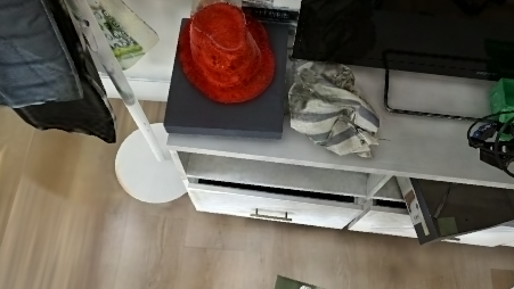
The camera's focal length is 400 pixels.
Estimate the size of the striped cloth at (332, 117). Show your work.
True size ≈ 24.7 cm
Endpoints: (301, 66), (353, 152)
Size in pixels = √((353 - 301)² + (152 - 66)²) = 100 px
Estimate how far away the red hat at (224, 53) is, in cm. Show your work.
True size ≈ 23.3 cm
Endpoints: (209, 5), (240, 102)
Size in pixels = √((240 - 209)² + (102 - 5)²) = 102 px
Depth = focal length · true size / size in pixels = 400 · 23.3 / 102 = 91.4 cm
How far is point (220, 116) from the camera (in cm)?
91.6
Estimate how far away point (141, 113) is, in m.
1.197
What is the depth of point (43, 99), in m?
0.791
